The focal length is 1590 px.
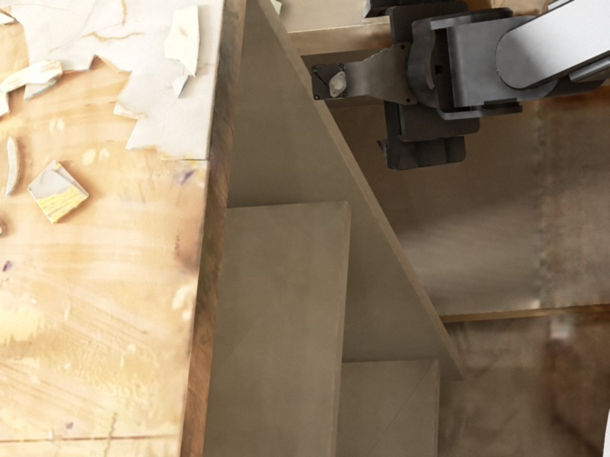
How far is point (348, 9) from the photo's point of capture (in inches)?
53.87

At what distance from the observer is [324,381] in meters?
1.433

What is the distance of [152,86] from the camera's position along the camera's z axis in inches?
41.66

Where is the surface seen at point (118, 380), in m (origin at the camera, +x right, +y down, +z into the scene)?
(-0.114, 0.093, 0.970)

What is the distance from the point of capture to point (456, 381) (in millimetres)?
1927

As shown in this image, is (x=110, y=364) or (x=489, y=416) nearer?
(x=110, y=364)

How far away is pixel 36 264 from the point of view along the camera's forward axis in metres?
1.025

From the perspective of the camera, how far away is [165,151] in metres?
1.032

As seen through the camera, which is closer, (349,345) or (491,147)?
(349,345)

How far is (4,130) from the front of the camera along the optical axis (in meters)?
1.081

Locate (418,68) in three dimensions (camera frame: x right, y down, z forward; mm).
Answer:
(83, -116, 1158)

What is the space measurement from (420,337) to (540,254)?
200mm

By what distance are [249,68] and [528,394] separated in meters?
0.738

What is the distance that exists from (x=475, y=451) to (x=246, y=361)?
0.509 m

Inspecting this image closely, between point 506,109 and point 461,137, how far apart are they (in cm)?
13.5

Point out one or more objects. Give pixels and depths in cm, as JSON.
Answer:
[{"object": "grey yellow fragment", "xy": [62, 191], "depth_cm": 104.1}, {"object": "cream shard", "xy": [180, 47], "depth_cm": 106.3}]

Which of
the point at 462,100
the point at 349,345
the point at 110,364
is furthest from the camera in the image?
the point at 349,345

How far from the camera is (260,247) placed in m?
1.513
